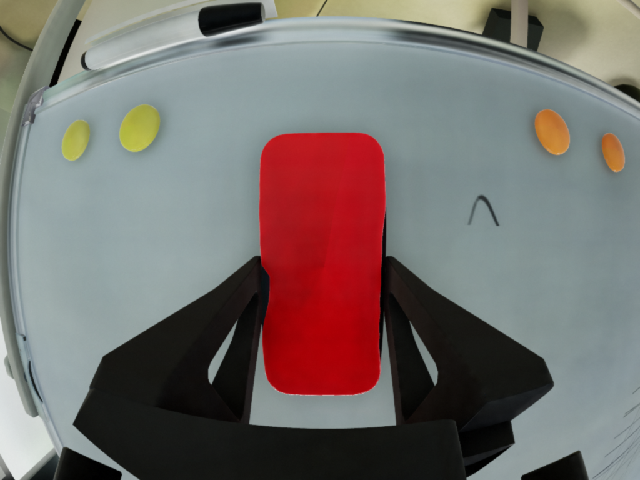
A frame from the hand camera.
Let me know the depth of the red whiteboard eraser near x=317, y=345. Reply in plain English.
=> Seen from the camera, the red whiteboard eraser near x=317, y=345 lies at a depth of 4.2 inches.
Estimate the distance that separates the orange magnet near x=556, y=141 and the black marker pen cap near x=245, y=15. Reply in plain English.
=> The 3D distance between the orange magnet near x=556, y=141 and the black marker pen cap near x=245, y=15 comes to 7.1 inches.
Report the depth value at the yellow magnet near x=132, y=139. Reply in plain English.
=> Measured from the camera, the yellow magnet near x=132, y=139 is 4.9 inches away.
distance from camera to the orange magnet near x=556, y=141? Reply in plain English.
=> Looking through the camera, the orange magnet near x=556, y=141 is about 4.5 inches away.
